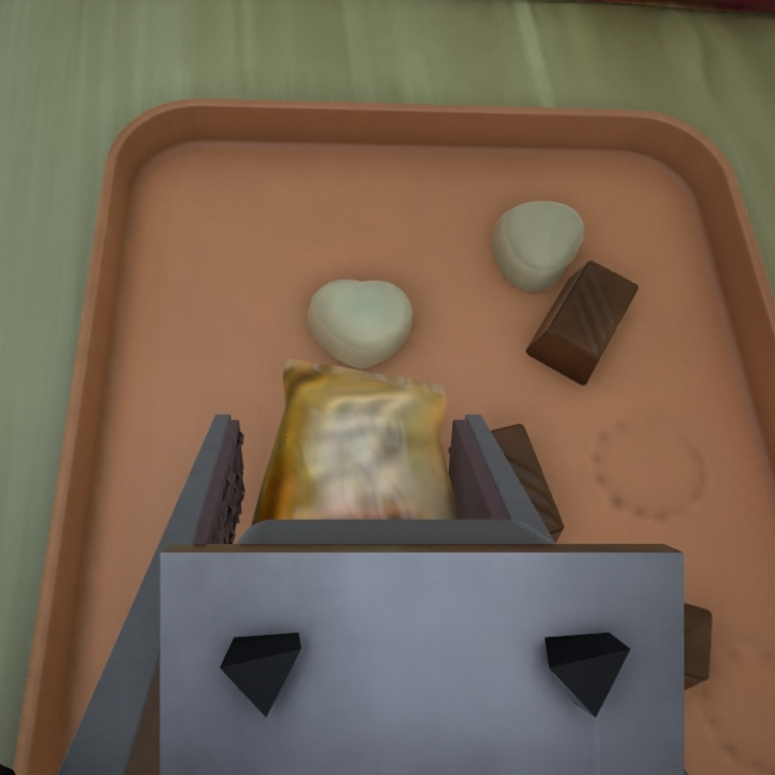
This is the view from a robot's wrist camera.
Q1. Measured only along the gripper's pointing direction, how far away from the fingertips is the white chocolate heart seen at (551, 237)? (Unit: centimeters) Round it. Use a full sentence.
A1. Along where the gripper points, the separation between its tips and the white chocolate heart seen at (551, 237) is 9 cm.

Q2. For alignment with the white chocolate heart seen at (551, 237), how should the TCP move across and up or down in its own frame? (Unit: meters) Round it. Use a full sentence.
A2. The in-plane displacement from the gripper axis to the white chocolate heart seen at (551, 237) amounts to 0.07 m to the right and 0.03 m up.

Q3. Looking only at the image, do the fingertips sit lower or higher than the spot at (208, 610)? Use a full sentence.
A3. The fingertips are higher in the image.

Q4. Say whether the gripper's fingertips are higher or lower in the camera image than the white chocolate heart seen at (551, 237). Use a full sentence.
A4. In the camera image, the gripper's fingertips appear lower than the white chocolate heart seen at (551, 237).

